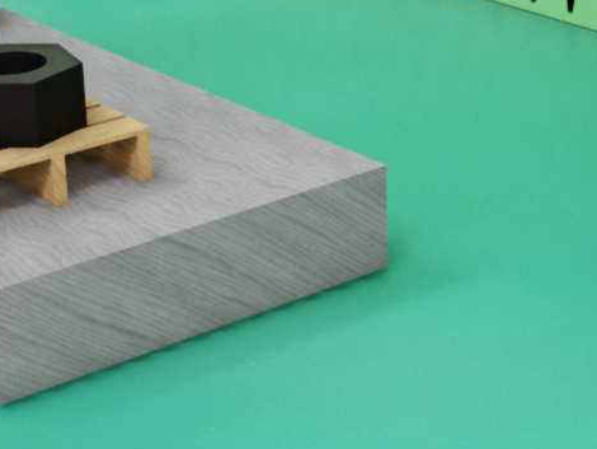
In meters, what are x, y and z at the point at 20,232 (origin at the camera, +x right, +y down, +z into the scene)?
(-0.176, 0.005, 1.188)

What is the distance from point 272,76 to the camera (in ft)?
5.622

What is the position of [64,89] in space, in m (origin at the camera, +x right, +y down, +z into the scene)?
(-0.153, -0.088, 1.226)

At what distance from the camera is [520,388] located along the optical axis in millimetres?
1148

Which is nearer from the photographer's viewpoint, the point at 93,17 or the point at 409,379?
the point at 409,379

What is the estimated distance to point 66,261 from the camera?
1144mm

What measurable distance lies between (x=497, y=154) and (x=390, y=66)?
0.244 m

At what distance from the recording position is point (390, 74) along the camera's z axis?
171.2cm

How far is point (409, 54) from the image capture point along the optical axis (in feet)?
5.792

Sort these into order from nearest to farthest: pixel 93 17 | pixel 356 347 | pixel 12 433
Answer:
pixel 12 433
pixel 356 347
pixel 93 17

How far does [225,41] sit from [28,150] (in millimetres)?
625

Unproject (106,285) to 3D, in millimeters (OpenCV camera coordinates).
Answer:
(-119, 38, 1159)

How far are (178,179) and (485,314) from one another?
0.734 feet

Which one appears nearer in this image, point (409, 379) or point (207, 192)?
point (409, 379)

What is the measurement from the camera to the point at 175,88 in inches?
56.72

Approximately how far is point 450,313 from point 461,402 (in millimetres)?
125

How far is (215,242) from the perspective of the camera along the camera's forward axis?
1.205 metres

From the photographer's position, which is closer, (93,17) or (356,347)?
(356,347)

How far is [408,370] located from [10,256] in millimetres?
256

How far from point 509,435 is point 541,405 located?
0.141 ft

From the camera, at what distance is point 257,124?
1362 millimetres

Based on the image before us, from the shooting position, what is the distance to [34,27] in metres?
1.599

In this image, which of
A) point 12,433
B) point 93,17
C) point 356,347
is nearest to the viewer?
point 12,433
